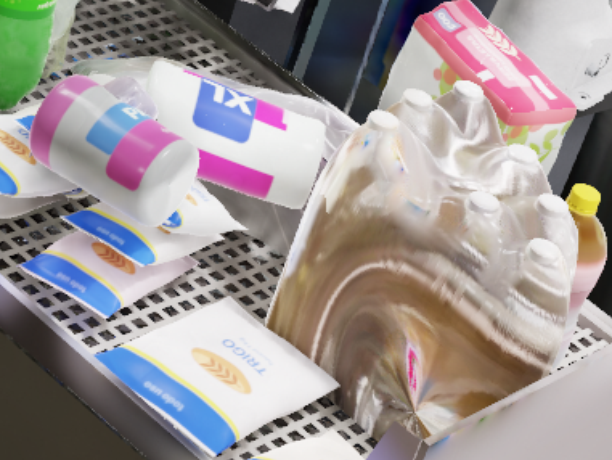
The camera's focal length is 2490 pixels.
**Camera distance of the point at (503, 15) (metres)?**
3.05 meters

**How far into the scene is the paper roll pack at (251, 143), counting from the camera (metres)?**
2.46 meters

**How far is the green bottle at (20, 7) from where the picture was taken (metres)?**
2.61 meters

